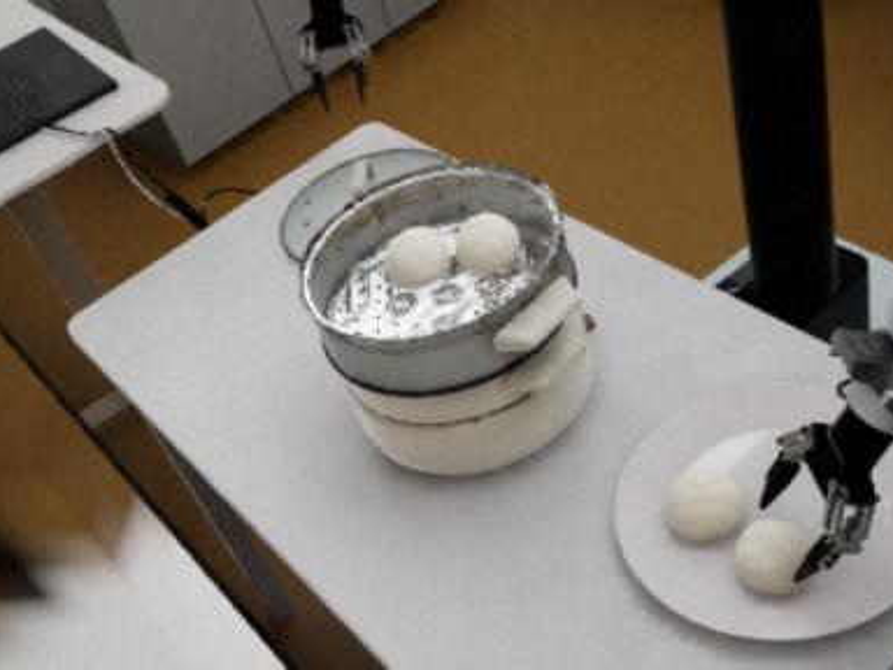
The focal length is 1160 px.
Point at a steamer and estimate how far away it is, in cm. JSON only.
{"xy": [517, 317], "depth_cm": 116.2}
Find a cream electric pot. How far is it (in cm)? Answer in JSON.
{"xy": [396, 422], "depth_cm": 126.1}
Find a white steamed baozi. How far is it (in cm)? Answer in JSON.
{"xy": [773, 561], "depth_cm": 106.6}
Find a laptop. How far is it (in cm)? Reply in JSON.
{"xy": [43, 91], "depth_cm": 190.9}
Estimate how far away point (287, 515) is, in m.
1.32
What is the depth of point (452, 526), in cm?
124.9
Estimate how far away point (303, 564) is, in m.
1.26
